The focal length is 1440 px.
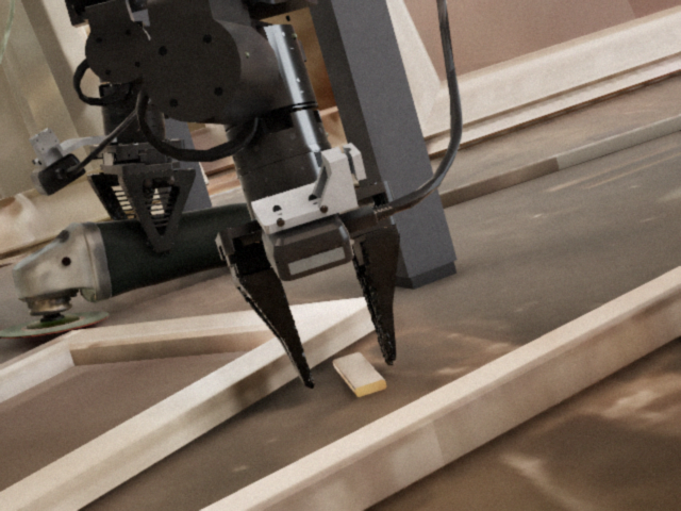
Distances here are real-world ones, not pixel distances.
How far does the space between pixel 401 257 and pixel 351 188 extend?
0.309m

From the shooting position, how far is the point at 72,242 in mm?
1283

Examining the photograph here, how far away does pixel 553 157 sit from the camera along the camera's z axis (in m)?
1.405

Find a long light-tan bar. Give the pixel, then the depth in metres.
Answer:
(370, 464), 0.639 metres

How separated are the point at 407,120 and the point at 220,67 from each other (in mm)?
323

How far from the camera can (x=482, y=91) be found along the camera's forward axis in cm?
173.8

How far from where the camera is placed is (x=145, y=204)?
1.285 metres

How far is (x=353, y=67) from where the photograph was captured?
3.390 ft

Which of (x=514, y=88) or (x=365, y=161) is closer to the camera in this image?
(x=365, y=161)

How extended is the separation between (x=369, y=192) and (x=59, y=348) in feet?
1.316

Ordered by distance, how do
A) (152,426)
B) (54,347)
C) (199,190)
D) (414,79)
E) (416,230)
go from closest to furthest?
(152,426), (416,230), (54,347), (199,190), (414,79)

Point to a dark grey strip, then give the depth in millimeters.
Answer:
[468, 190], 1381 millimeters

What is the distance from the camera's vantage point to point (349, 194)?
2.478 feet

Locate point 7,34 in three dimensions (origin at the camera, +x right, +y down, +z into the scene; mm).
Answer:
(-440, -292, 1901)

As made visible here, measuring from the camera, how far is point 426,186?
30.77 inches

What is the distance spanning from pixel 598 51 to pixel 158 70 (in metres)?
1.131

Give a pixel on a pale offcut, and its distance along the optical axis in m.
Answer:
[354,371], 0.858 m

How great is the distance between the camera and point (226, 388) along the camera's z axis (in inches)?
33.42

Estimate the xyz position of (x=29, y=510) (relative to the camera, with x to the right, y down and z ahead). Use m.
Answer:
(-0.158, 0.129, 0.730)

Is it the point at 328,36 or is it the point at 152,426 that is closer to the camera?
the point at 152,426
